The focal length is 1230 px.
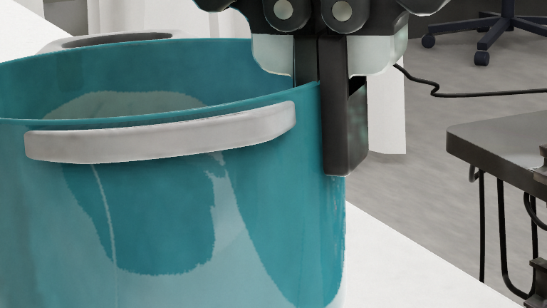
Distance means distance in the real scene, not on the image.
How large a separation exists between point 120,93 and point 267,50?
0.305 ft

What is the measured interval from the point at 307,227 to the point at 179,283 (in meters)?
0.038

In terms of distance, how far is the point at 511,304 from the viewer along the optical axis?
450mm

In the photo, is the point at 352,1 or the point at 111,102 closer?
the point at 352,1

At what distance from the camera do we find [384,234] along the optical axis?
20.38 inches

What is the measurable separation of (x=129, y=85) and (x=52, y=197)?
4.21 inches

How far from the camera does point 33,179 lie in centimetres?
29.9

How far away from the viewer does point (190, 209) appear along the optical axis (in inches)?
11.76

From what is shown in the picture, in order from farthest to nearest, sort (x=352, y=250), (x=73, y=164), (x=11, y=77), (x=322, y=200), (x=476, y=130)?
(x=476, y=130), (x=352, y=250), (x=11, y=77), (x=322, y=200), (x=73, y=164)

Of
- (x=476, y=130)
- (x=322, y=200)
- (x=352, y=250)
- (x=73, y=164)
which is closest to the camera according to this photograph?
(x=73, y=164)

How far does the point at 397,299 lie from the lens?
0.457m

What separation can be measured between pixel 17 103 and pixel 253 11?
0.099 m

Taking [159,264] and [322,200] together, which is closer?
[159,264]

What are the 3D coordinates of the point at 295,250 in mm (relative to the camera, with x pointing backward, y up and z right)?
(-318, -25, 6)

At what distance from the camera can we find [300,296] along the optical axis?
0.322 meters

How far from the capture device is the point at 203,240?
302mm

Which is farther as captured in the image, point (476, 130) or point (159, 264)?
point (476, 130)

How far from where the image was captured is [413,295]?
459 mm

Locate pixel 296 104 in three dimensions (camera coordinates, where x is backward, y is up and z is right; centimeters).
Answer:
(-30.9, 1.2, 0.6)

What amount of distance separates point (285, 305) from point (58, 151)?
7.5 centimetres

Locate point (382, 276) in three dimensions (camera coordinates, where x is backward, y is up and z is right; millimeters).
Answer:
(-477, -47, 42)

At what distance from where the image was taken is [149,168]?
0.294 meters

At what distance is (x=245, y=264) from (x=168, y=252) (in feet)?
0.067
